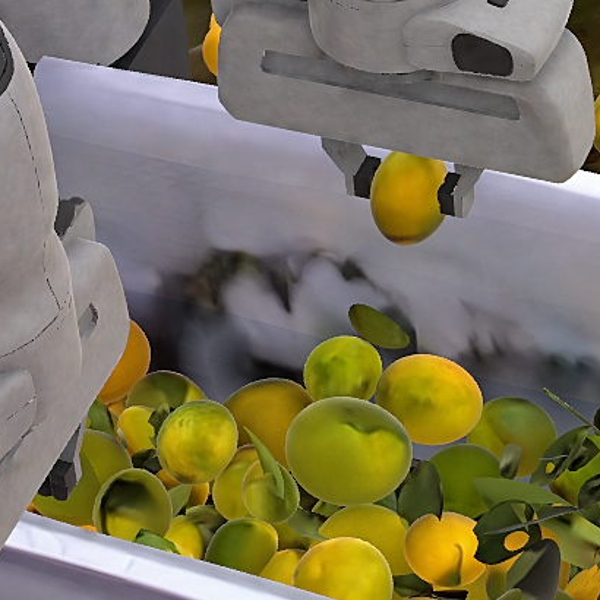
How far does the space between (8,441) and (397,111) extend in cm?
44.0

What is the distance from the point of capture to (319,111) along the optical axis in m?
1.610

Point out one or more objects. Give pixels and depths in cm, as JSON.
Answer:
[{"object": "orange", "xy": [411, 207], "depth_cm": 162.6}]

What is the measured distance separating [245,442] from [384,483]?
109 mm

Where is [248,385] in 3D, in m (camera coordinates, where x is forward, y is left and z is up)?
(1.878, 0.032, -0.052)

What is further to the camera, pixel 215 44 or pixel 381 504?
pixel 215 44

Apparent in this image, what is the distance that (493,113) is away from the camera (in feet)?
5.140

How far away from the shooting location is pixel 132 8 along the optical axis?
2026 millimetres

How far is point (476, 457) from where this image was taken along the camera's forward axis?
1828mm

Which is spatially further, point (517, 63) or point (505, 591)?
point (505, 591)

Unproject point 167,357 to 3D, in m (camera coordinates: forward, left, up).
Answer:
(1.982, 0.085, -0.037)

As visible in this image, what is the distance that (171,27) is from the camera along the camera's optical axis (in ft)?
6.860

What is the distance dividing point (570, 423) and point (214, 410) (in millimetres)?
221

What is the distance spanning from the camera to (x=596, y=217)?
5.745 ft

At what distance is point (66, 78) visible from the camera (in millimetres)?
1853

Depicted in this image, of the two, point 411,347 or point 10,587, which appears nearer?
point 10,587

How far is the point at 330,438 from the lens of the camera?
1776mm

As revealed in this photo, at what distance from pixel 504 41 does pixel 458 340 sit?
389mm
